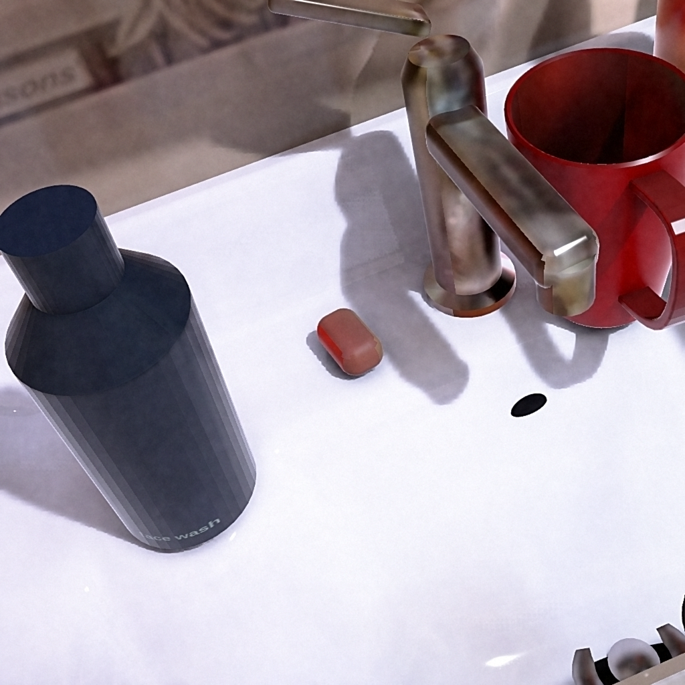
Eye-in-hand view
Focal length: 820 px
Query: Between the small reddish-brown block at x=348, y=336 and the dark blue bottle at x=169, y=433, which is nearer the lens?
Result: dark blue bottle
Query: Say the depth of the brownish metal tap at x=483, y=188. (in metres) No need to be exact. Just the number.
Result: 0.30
Query: Find the depth of the spot at x=151, y=599. (in metres) No need to be exact. Just the number.
Result: 0.34
Query: does the spot at x=37, y=341 exceed 0.6 metres in distance from the camera
Result: Nope
Query: distance camera the spot at x=98, y=478
(in metres) No need to be exact. Just the number.
Result: 0.30
Query: Could you tell me how far apart the brownish metal tap at x=483, y=188 and the small reddish-brown block at x=348, y=336 really are in metres? No need to be exact. Just the number.
Result: 0.11
